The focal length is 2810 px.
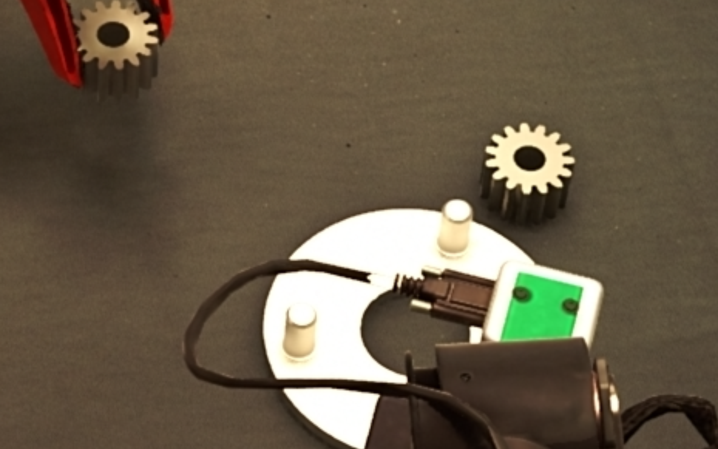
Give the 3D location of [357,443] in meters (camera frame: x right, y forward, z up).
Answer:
(-0.001, 1.241, -0.097)

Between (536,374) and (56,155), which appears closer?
(536,374)

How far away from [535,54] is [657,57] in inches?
2.37

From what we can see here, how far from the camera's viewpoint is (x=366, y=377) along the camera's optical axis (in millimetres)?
1262

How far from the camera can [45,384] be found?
1257mm

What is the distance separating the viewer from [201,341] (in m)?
1.28

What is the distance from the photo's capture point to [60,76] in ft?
4.22

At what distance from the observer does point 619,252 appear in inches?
52.08

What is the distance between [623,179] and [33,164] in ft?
0.92

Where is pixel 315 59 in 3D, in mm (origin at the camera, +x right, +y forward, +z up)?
(-21, 1380, 81)

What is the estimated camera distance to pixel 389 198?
133.2 cm

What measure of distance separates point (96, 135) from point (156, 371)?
0.454ft

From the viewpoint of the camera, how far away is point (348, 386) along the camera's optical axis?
925 mm

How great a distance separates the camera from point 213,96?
4.467ft

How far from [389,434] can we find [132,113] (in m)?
0.32

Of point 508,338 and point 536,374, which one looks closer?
point 536,374
